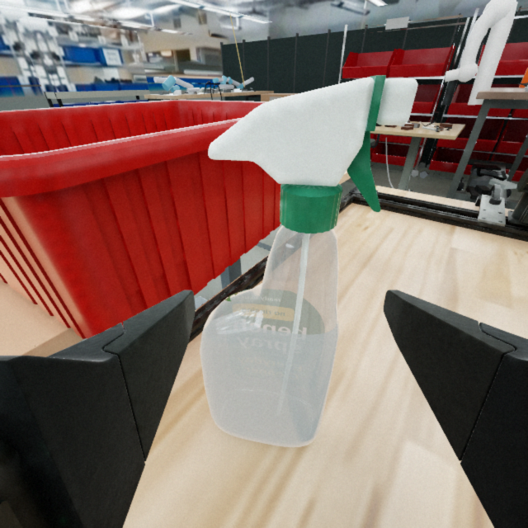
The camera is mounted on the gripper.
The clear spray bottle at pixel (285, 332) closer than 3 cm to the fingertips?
No

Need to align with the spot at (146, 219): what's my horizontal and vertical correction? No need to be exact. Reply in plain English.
13 cm to the left and 0 cm up in the end effector's frame.

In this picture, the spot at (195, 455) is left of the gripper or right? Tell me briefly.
From what I can see, left.

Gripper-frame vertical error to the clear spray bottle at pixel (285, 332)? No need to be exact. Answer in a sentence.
The up/down offset of the clear spray bottle at pixel (285, 332) from the tool axis, in the tool frame, is 4 cm down.

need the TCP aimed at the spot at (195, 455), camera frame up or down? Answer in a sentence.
It has to go down to point at the spot at (195, 455).

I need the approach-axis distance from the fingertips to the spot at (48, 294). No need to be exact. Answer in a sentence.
That'd be 15 cm.

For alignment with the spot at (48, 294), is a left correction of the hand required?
Yes

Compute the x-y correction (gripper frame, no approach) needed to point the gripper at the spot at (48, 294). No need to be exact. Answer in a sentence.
The sideways and vertical offset from the gripper's axis to the spot at (48, 294) is 24 cm to the left and 8 cm down.

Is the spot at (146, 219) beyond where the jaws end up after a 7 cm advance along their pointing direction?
Yes

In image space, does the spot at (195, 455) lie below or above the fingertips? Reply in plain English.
In the photo, the spot at (195, 455) is below the fingertips.

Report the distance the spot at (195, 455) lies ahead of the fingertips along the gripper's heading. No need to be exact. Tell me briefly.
6 cm in the pointing direction.

